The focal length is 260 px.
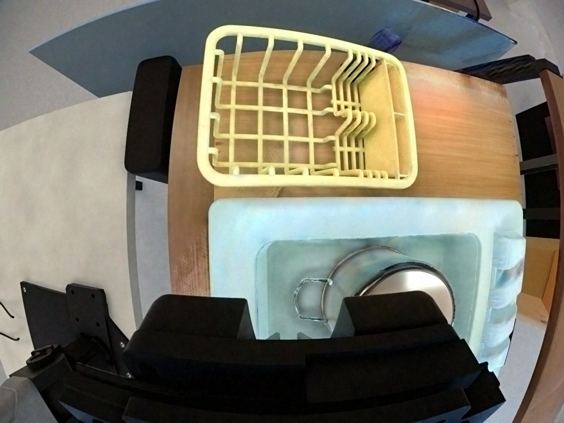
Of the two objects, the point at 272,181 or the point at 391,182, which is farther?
the point at 391,182

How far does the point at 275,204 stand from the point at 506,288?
0.623 ft

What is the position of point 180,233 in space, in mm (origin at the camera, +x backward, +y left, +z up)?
(-256, 103, -23)

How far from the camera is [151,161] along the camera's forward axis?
0.26 meters

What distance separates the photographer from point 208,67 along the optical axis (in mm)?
167

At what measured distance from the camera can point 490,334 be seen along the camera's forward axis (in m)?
0.15

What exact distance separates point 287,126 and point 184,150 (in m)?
0.11

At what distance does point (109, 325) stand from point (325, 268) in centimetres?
28.4

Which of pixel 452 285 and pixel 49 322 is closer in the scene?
pixel 452 285

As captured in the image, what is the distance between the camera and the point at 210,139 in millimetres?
257

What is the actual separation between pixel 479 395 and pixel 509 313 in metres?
0.20

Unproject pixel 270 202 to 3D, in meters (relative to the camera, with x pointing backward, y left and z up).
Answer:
(-0.163, 0.007, 0.006)

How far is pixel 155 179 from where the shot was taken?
31.4 centimetres

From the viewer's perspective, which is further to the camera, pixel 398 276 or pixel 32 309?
pixel 32 309

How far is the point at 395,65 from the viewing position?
0.689ft

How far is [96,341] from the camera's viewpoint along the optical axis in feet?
0.84

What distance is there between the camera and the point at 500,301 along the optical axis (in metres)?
0.15
